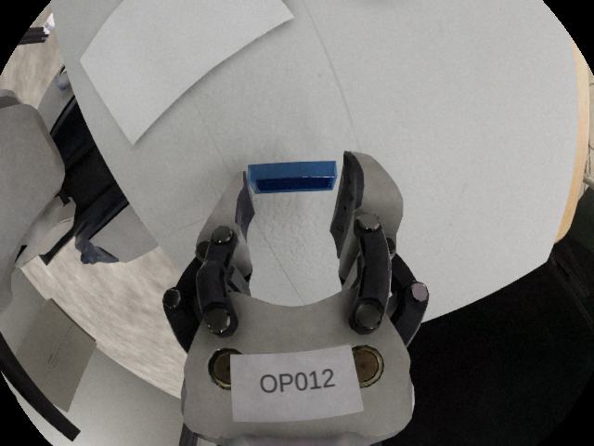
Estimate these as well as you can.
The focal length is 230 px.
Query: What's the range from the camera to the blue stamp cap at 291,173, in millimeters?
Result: approx. 120 mm
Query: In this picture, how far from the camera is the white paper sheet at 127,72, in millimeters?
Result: approx. 108 mm
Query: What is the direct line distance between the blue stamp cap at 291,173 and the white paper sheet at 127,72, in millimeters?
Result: approx. 147 mm
